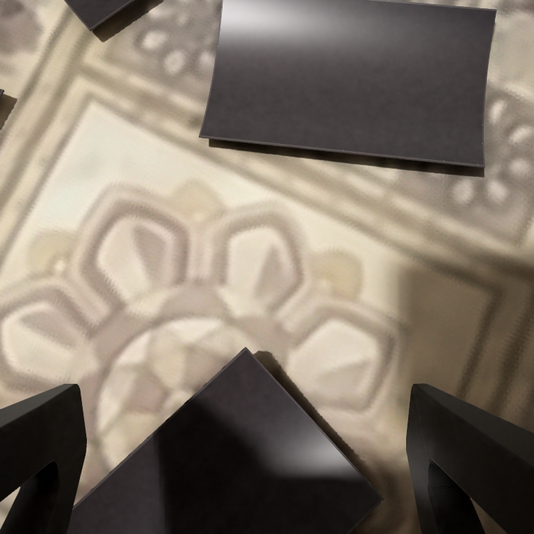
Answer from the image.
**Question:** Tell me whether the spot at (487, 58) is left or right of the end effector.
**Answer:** Right for the spot at (487, 58).

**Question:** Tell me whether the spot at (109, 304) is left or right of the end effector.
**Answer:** Left for the spot at (109, 304).

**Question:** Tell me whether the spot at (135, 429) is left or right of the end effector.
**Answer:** Left for the spot at (135, 429).

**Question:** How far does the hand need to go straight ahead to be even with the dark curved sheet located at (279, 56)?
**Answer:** Around 10.0 centimetres forward.

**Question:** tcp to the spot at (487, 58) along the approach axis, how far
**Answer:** Looks like 9.5 centimetres.

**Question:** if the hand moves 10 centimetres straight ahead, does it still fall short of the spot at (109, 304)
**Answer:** no

